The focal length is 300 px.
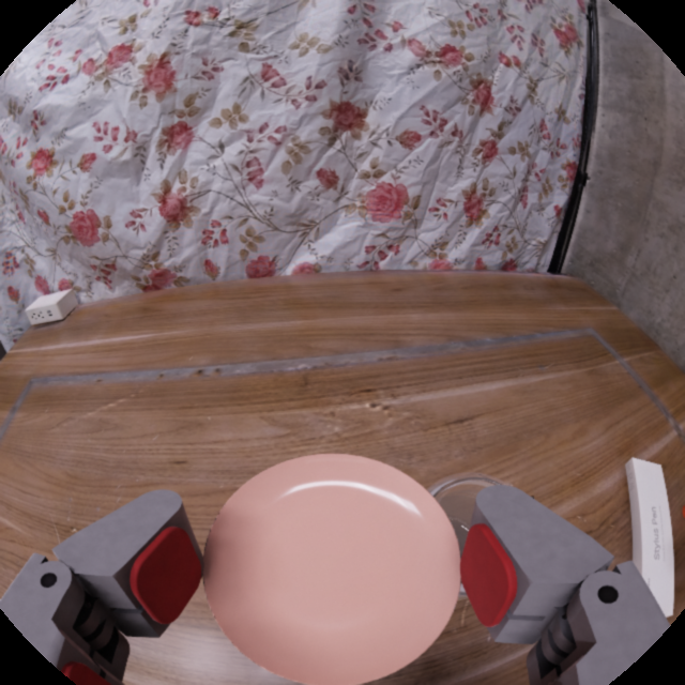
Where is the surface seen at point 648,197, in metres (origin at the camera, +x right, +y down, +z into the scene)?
(0.713, -0.339, 0.371)

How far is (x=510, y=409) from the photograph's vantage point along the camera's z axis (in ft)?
1.007

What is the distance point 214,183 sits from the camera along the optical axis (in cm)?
42.8

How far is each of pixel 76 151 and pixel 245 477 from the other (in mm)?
597

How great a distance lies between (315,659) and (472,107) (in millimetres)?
710

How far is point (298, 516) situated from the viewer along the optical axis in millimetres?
111

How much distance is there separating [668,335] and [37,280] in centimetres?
150.0

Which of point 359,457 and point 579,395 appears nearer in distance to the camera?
point 359,457

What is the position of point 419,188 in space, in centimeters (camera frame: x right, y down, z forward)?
(14.6, -29.4, 50.7)

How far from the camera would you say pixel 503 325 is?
0.446 metres

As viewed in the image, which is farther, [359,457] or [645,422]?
[645,422]

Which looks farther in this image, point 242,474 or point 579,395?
point 579,395

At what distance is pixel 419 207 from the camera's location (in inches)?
21.02

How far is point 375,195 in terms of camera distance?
20.17 inches

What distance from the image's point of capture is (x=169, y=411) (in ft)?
0.984

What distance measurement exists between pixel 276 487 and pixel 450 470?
19.4cm

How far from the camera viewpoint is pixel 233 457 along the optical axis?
0.855ft
